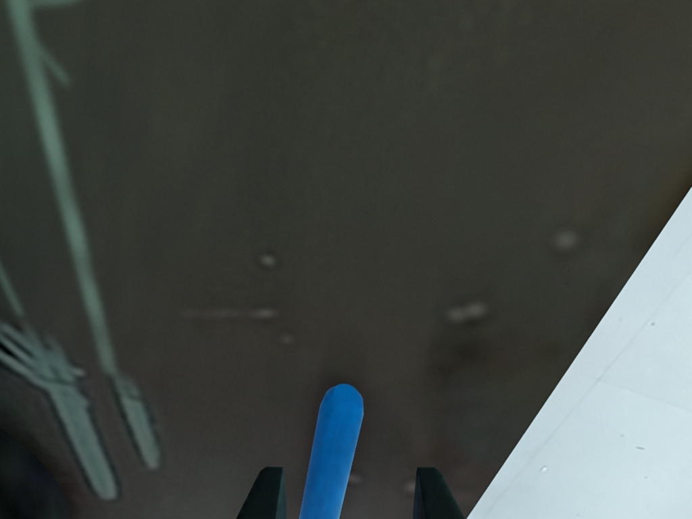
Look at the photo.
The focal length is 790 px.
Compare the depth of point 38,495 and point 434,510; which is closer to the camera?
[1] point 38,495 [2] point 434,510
[2] point 434,510
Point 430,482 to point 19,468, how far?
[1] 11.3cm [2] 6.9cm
[2] 6.9cm
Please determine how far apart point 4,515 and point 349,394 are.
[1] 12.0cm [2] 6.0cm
[2] 6.0cm
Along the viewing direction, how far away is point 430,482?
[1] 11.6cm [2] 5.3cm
[1] 11.6cm
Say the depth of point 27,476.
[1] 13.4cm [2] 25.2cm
[1] 13.4cm
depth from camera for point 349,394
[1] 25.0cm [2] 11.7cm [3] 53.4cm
[2] 11.7cm
